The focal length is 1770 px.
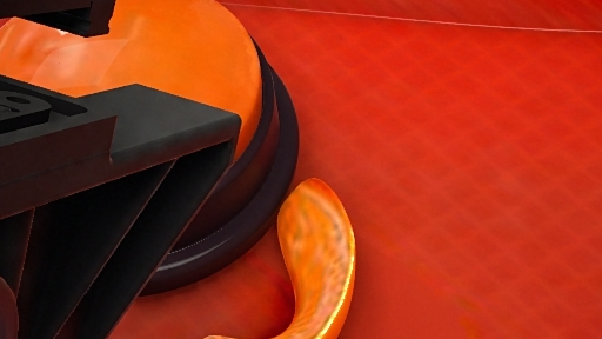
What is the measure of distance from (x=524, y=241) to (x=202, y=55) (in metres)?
0.092

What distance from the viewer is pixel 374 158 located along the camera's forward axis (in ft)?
1.487

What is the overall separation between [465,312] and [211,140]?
156mm

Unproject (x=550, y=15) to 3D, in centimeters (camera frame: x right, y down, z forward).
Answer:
(6.7, -4.1, 47.7)

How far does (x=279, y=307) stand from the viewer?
16.78 inches

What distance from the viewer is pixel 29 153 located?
0.222 m

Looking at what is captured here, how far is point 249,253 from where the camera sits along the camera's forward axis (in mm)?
436

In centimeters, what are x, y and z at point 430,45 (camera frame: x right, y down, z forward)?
(3.5, -3.3, 47.6)

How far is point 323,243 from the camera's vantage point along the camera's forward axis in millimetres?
422

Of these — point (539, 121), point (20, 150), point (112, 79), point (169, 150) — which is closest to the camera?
point (20, 150)

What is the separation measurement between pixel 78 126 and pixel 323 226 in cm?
19.6

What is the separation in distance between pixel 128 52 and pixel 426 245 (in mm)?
87

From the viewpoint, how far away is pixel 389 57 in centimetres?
47.4

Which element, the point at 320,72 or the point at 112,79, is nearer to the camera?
the point at 112,79

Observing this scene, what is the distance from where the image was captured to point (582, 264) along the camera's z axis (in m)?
0.432

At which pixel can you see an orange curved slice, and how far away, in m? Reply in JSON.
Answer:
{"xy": [321, 264], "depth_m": 0.420}

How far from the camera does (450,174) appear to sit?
0.449 m

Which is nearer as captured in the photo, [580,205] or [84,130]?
[84,130]
